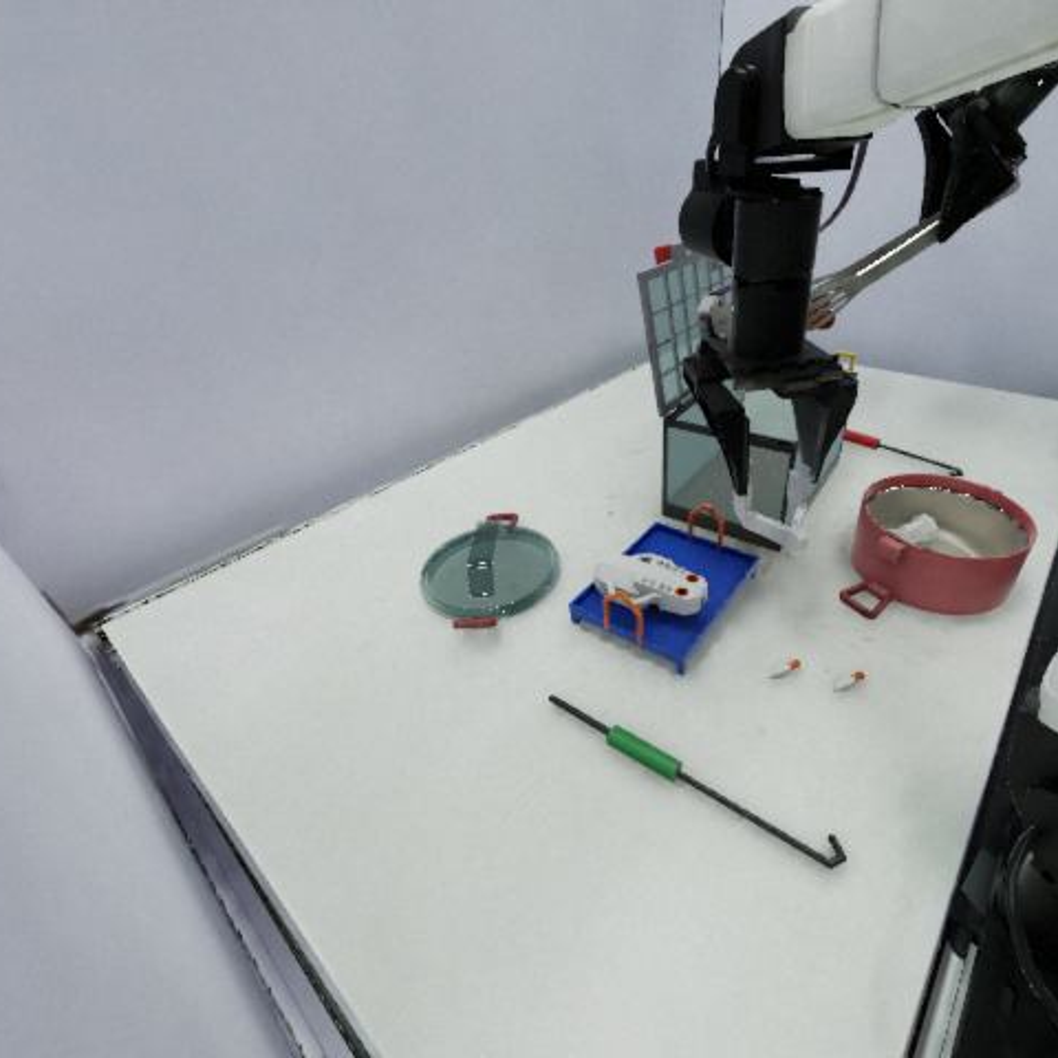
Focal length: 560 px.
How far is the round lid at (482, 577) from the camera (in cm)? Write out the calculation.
Physical size ≈ 14.4 cm
Edge pixels: (429, 610), (548, 538)
Size in the image = √((548 - 429)² + (610 - 538)²) = 139 px
Depth = focal length × physical size / size in the image = 560 × 14.4 / 139 = 58.0 cm
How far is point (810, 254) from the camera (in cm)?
37.9
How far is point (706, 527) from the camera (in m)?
0.636
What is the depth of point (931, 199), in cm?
64.4
